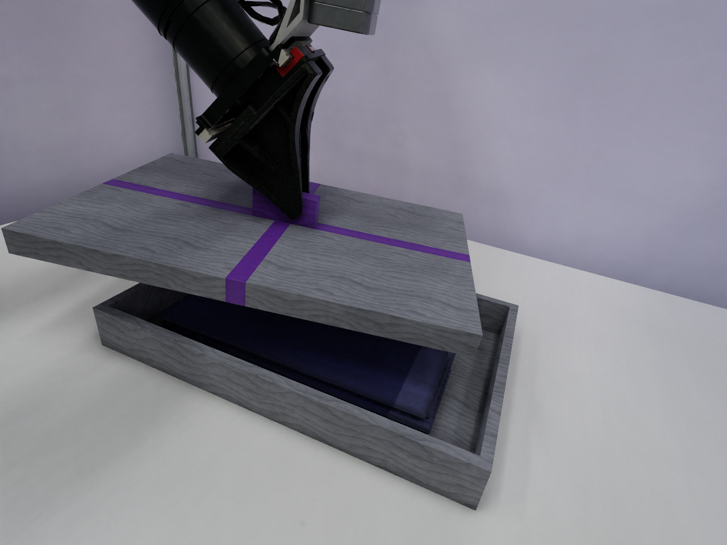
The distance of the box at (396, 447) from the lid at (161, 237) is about 224 millimeters.
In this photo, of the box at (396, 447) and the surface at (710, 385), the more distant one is the surface at (710, 385).
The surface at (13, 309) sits 386 millimeters from the camera.
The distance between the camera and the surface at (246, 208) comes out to 377 millimeters.
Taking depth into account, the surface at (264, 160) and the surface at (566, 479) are 320 millimeters apart.
